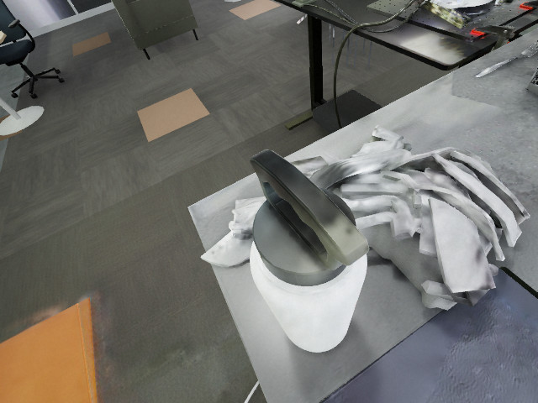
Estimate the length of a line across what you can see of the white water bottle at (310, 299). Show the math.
Physical size ≈ 7.4 cm
Edge pixels: (261, 294), (355, 304)
Size in the image = √((355 - 261)² + (304 - 294)²) = 95 px
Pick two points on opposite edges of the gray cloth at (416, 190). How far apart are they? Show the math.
Physical size ≈ 26.8 cm
Edge pixels: (368, 139), (495, 275)
Size in the image = √((495 - 368)² + (275 - 139)²) = 186 px
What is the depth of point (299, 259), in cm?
15.5
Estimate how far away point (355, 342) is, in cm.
33.0
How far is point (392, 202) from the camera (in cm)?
33.2
